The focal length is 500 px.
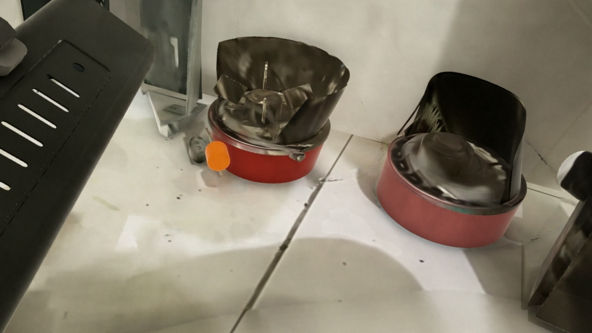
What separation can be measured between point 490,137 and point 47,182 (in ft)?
1.488

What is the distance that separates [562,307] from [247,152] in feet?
0.978

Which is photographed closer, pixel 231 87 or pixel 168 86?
pixel 231 87

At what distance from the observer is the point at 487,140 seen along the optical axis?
531mm

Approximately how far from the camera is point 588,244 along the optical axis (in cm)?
38.9

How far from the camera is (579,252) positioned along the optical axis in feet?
1.284

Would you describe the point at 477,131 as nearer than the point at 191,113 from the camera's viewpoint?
Yes

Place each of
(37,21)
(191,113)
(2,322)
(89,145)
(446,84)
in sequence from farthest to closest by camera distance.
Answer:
1. (191,113)
2. (446,84)
3. (37,21)
4. (89,145)
5. (2,322)

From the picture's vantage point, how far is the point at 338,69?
53.1 centimetres

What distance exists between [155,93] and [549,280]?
18.61 inches

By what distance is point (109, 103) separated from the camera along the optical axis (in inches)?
9.21

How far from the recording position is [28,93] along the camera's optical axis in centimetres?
20.1

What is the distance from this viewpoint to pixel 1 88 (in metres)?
0.193

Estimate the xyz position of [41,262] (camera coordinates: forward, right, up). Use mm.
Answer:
(165, -83, -32)

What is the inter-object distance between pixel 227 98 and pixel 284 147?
0.261 ft

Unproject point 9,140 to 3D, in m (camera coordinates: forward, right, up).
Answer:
(0.180, -0.102, 0.009)

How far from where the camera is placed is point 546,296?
1.352ft
